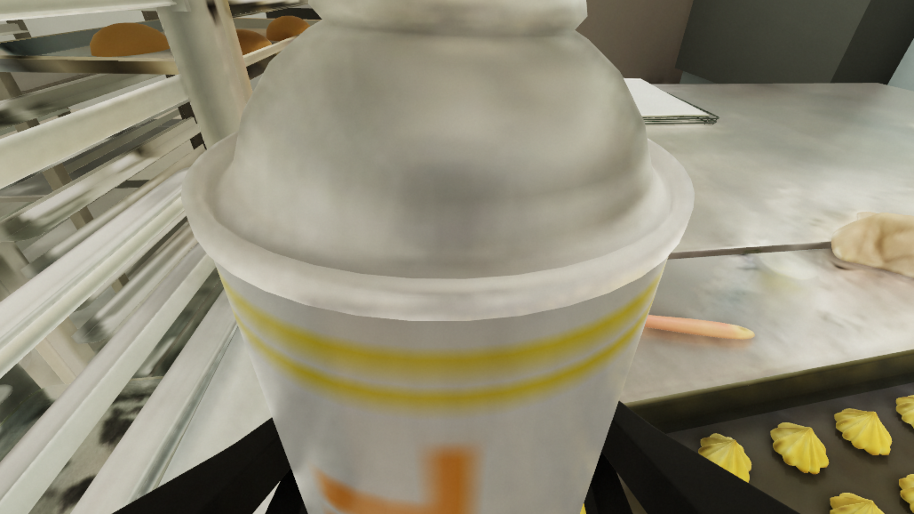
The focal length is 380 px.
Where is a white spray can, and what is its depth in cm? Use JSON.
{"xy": [426, 300], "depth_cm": 2.9}
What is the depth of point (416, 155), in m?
0.032
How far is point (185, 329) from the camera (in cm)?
101.4
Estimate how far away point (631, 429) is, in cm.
7.4
